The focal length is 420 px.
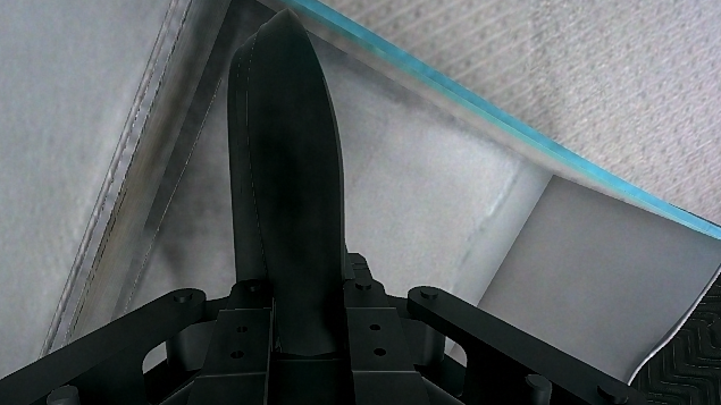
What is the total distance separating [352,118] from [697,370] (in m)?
0.249

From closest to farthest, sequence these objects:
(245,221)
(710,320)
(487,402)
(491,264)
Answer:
(487,402), (245,221), (491,264), (710,320)

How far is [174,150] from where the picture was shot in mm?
195

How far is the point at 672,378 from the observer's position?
0.859ft

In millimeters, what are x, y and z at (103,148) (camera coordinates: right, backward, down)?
(-66, -104, -14)

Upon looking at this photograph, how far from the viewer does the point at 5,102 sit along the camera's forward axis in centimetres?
11.2

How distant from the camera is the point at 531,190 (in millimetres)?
245

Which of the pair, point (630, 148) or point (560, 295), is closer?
point (560, 295)

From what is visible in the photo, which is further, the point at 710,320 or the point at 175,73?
the point at 710,320

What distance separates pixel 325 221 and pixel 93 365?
6.3cm

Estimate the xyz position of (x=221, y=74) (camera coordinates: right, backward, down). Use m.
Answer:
(-0.064, -0.191, -0.059)

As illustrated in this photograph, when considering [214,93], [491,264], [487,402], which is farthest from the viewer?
[491,264]

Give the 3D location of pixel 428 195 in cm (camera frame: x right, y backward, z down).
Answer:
(3.7, -23.2, -0.4)

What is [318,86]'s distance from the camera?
0.374ft

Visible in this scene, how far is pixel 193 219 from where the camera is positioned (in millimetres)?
205

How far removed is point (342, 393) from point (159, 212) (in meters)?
0.157

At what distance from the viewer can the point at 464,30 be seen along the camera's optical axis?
217mm

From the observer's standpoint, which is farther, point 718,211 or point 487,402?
point 718,211

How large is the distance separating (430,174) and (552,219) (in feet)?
0.229

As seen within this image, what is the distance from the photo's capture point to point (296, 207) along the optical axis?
115 millimetres

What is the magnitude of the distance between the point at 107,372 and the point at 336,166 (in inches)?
2.86

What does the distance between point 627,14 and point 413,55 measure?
12.0cm

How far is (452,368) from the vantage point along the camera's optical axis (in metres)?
0.119
